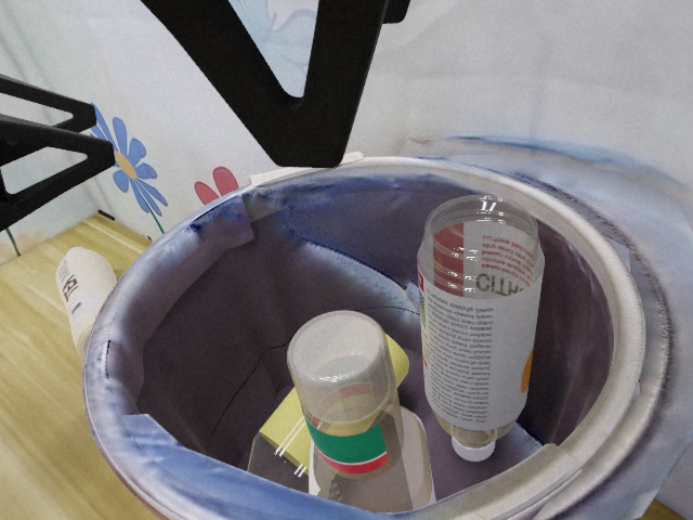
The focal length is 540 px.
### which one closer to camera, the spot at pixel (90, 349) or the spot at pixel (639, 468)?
The spot at pixel (639, 468)

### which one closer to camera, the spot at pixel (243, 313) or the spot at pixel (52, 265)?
The spot at pixel (243, 313)

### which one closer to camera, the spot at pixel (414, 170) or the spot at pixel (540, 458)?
The spot at pixel (540, 458)

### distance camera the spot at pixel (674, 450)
About 7.1 inches

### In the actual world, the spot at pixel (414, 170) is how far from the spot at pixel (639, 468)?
About 8.6 inches

